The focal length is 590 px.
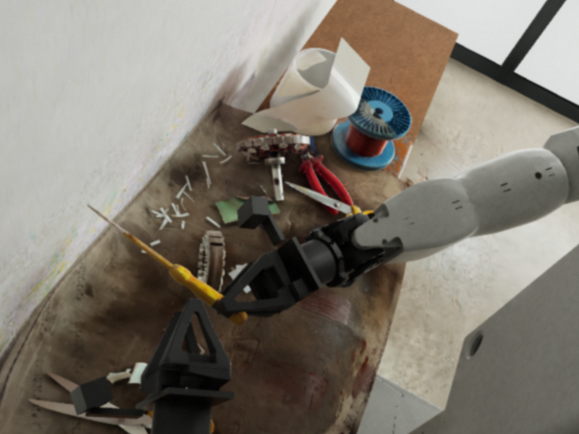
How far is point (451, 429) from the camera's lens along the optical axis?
0.55 meters

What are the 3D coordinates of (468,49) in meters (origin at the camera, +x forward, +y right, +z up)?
(2.137, 0.646, 0.605)

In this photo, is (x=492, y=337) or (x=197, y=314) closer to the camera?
(x=492, y=337)

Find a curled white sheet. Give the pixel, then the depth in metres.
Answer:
[336, 90], 1.033 metres

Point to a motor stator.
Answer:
[250,146]

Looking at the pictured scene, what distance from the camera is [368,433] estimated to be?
1036 mm

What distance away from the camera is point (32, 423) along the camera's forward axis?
0.72 m

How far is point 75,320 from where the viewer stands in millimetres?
803

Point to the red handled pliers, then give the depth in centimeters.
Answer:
[305, 169], 105.6 centimeters

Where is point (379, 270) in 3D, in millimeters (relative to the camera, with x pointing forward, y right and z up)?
(1001, 152, -90)

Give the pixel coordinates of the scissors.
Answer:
[343, 209]

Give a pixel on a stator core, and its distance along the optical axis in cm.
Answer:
(212,275), 81.0 cm

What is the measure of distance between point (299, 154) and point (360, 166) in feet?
0.39

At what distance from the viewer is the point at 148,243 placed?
904mm

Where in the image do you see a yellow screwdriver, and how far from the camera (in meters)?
(184,279), 0.640 meters

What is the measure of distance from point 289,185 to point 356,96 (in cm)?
19.9

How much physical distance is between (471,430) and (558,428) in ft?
0.43

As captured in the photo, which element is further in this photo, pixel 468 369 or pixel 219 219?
pixel 219 219

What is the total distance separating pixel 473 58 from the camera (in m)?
2.15

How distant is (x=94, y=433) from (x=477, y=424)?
47.1cm

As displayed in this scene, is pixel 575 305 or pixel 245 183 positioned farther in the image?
pixel 245 183

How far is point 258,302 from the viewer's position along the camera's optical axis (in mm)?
658

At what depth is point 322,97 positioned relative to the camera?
1028 mm
